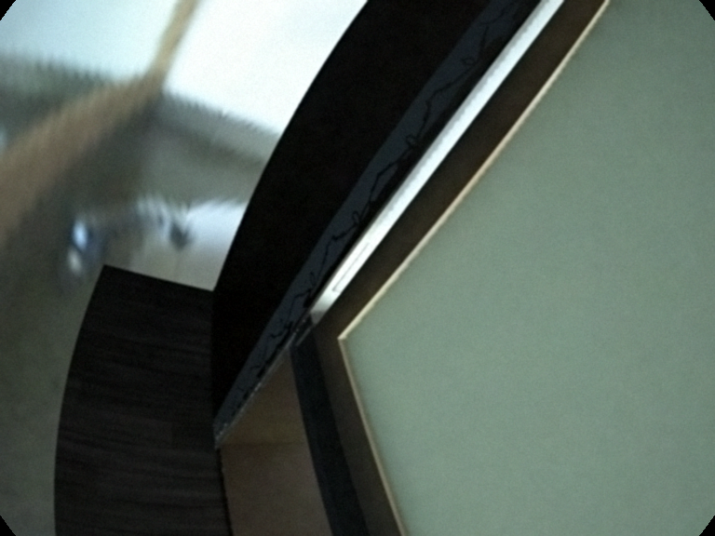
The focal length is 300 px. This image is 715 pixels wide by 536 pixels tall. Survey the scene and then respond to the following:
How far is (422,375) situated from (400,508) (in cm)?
17.1

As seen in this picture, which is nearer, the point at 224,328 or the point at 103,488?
the point at 103,488

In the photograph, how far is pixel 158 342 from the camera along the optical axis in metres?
1.215

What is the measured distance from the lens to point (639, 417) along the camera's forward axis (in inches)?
4.94

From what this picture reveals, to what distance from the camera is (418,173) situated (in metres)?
0.406

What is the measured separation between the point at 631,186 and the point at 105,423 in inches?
61.21

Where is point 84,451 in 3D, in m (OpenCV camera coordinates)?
(-1.051, 0.707, 0.646)

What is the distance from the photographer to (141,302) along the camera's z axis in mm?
1290

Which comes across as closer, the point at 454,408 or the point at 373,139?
the point at 454,408

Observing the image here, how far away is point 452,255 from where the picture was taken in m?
0.314

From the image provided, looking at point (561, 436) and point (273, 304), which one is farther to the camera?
point (273, 304)

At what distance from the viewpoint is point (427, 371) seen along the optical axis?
0.304 m

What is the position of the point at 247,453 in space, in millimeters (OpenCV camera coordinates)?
(-448, 754, 997)

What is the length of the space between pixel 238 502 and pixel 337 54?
5.831 feet

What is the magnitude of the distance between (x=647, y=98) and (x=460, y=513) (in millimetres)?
429

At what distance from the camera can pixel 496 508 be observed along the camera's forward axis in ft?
0.616

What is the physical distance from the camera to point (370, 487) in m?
0.310

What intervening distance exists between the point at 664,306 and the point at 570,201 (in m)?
0.122

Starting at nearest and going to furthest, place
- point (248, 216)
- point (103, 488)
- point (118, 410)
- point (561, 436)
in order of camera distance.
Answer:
point (561, 436) → point (103, 488) → point (118, 410) → point (248, 216)

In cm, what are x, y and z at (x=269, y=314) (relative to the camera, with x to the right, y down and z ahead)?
(-53.1, 28.4, 173.9)

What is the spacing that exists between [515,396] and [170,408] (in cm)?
135.2

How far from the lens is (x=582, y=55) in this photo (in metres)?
0.200

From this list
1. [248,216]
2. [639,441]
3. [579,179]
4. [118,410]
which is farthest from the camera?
[248,216]
